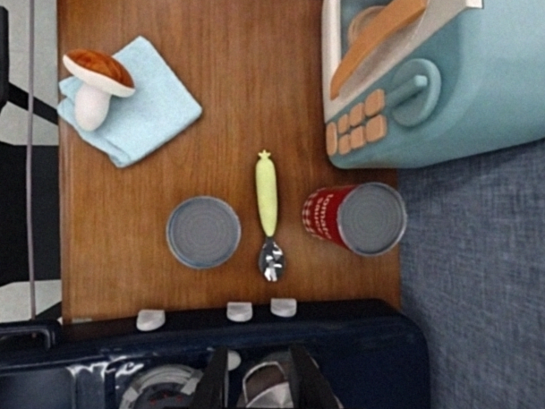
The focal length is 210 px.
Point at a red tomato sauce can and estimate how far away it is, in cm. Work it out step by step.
Location: (373, 220)
Endpoints: (354, 185), (354, 252)
Apparent size = 252 - 185 = 67 px
Real size ≈ 5.9 cm
Distance = focal length · real size / apparent size = 210 · 5.9 / 67 = 18.5 cm
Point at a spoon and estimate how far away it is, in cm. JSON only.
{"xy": [268, 259], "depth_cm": 25.7}
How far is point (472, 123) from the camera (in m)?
0.13
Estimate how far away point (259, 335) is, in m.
0.21
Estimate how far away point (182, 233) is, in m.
0.20
